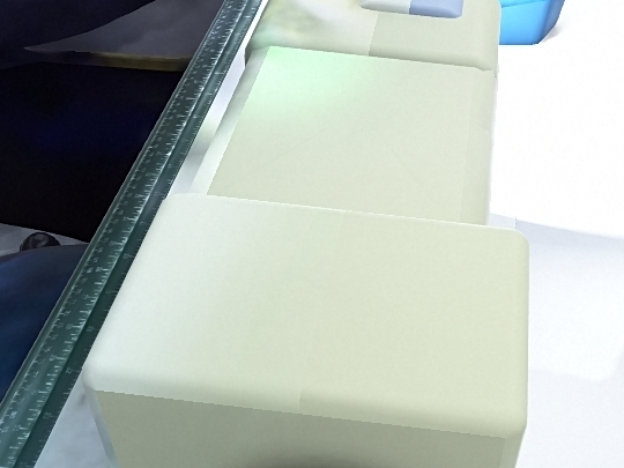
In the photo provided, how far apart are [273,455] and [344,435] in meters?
0.025

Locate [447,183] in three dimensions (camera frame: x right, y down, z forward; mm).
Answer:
(47, -18, 300)

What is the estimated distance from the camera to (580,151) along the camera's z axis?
68.9 cm

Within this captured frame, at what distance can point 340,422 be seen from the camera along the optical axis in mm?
232

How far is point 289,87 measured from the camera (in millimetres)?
344

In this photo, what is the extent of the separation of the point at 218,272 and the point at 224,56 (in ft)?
1.854

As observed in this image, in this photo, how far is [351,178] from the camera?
302mm

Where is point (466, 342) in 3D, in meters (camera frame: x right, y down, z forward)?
(0.043, 0.030, 0.241)

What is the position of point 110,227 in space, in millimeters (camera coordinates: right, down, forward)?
(-139, -4, 639)

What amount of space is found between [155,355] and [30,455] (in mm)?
294

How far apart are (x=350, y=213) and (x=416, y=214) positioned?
0.022 meters

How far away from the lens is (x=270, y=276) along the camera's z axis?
0.860 ft

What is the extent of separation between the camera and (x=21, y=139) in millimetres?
1218

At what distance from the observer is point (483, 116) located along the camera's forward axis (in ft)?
1.091

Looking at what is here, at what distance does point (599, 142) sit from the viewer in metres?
0.697

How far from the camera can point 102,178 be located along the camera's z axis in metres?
1.239
